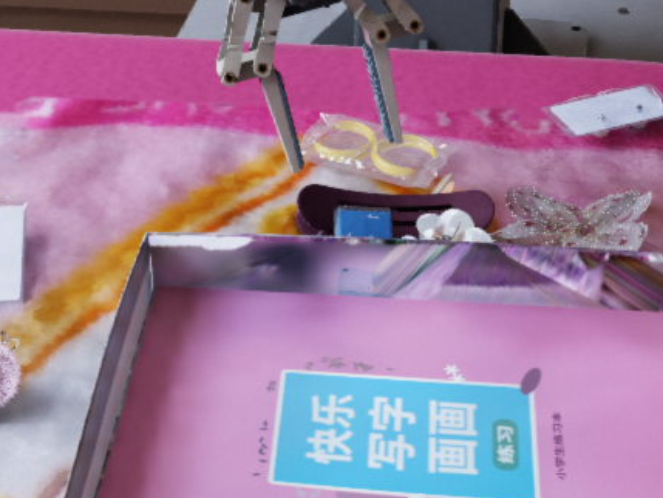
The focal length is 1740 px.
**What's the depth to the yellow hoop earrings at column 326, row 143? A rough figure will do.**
108 centimetres.

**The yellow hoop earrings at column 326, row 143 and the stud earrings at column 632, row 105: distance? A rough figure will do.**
19 centimetres.

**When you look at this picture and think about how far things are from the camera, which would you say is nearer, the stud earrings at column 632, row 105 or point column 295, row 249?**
Point column 295, row 249.

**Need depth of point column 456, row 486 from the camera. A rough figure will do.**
84 centimetres.

